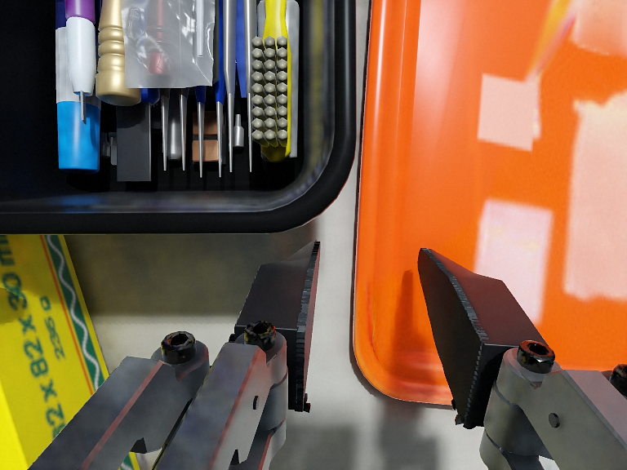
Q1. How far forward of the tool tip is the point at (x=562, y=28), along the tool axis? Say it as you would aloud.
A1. Four centimetres.

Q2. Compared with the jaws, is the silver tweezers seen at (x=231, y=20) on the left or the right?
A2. Left.

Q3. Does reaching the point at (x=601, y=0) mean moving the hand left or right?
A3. Right.

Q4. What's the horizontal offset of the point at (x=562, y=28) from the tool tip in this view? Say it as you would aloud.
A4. Right: seven centimetres.

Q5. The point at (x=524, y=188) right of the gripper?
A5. Yes.

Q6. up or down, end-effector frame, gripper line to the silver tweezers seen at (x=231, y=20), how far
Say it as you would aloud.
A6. Up: seven centimetres.

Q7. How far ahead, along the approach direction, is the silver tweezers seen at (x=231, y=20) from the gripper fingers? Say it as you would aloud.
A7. Two centimetres.

